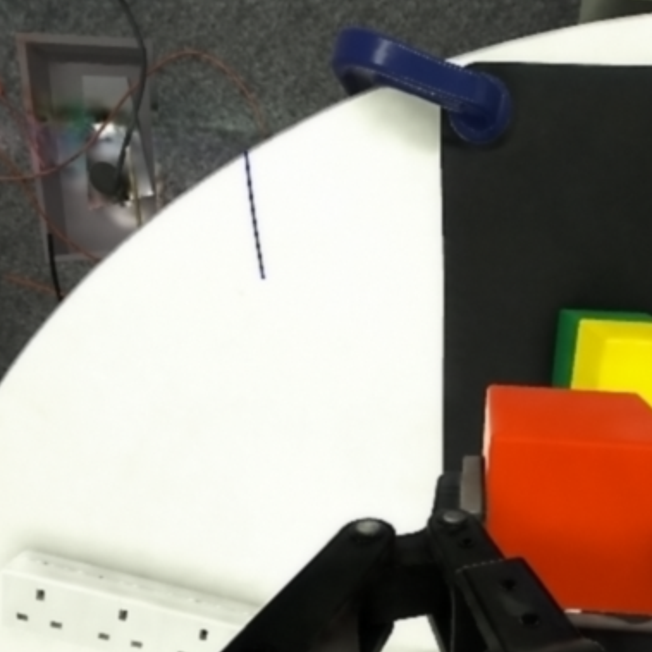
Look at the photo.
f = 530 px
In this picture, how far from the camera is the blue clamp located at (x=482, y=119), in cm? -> The depth is 27.6 cm.
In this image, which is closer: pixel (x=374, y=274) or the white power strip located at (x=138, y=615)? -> Pixel (x=374, y=274) is in front.
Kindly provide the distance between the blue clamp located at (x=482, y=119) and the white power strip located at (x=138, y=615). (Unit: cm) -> Best guess: 37.0 cm.
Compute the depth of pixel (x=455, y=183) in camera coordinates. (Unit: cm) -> Depth: 29.2 cm.
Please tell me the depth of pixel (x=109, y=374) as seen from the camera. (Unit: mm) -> It's roughly 364 mm from the lens.
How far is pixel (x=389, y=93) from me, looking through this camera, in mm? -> 297 mm from the camera.
